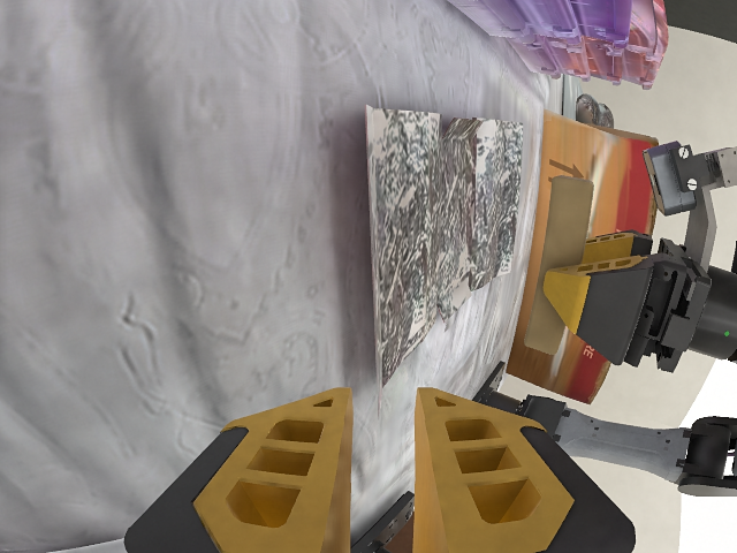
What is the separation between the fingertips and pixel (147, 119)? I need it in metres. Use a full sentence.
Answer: The gap from the gripper tips to pixel (147, 119) is around 0.107 metres.
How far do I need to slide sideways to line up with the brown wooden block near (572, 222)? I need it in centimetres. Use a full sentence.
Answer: Measured sideways from the fingers, the position of the brown wooden block near (572, 222) is 11.2 centimetres to the right.
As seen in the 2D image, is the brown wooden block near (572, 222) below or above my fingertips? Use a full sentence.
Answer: The brown wooden block near (572, 222) appears above the fingertips in the 2D image.
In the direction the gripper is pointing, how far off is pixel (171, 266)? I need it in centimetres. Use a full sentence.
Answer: The approach depth from the fingertips to pixel (171, 266) is about 1.6 centimetres.
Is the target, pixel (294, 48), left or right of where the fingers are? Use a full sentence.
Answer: The lateral correction needed for pixel (294, 48) is to the left.
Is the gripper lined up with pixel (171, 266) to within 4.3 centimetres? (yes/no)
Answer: No.
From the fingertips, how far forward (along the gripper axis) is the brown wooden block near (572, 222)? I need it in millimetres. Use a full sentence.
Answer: Measured along the approach axis, the fingertips are short of the brown wooden block near (572, 222) by 102 millimetres.
